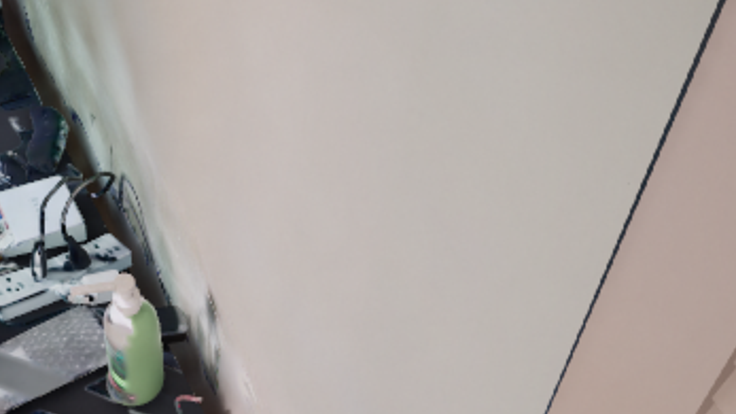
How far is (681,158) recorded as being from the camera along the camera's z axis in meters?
0.645

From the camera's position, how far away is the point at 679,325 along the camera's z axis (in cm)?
68.9

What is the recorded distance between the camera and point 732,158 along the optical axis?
0.611 meters

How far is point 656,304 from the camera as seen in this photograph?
0.702m

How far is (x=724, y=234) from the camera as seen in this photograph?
0.633 meters

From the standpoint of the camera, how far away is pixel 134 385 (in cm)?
154.9

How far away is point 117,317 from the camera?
1.478 meters

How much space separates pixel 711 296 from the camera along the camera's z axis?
25.85 inches

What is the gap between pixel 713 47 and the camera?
0.600 metres
